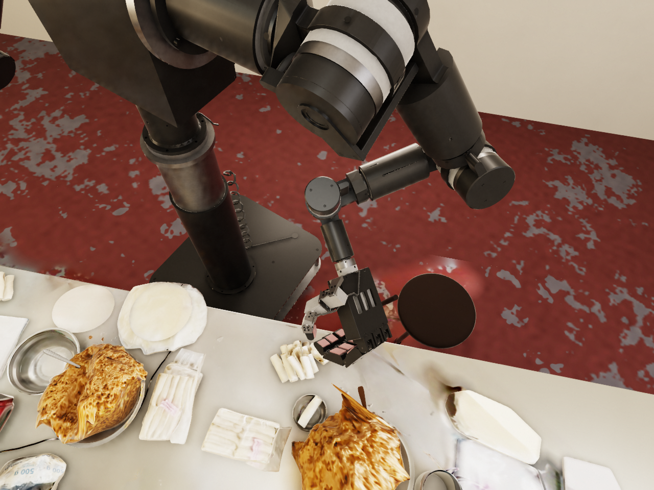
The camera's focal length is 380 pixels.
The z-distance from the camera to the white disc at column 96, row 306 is 1.08 m.
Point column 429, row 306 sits 1.47 m from the camera.
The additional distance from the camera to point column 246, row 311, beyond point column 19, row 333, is 0.52 m.
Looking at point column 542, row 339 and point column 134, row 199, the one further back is point column 134, row 199.
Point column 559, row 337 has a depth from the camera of 1.97 m.
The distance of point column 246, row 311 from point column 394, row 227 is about 1.07 m.
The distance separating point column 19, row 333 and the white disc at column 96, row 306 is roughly 0.19 m.
